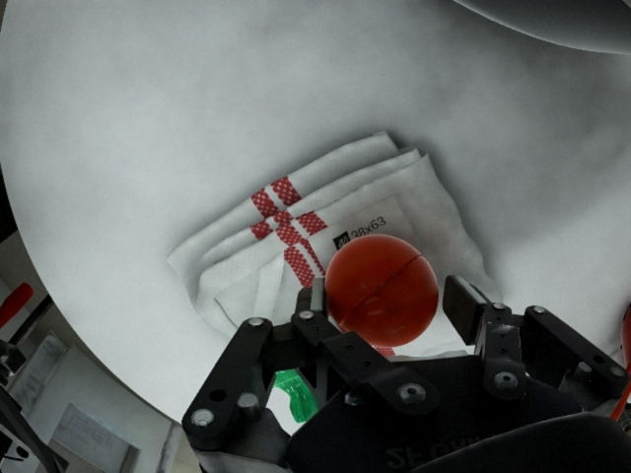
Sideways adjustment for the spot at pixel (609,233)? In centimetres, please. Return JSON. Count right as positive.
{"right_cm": 19.9}
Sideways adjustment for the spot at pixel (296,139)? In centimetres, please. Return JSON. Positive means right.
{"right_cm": -4.8}
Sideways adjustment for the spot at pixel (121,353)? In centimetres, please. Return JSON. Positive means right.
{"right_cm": -23.5}
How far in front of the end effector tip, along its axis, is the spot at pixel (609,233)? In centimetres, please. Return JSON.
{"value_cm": 2.2}
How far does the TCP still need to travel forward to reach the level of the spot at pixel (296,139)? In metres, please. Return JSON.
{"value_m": 0.012}
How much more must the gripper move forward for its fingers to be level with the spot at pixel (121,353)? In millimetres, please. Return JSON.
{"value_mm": 63}
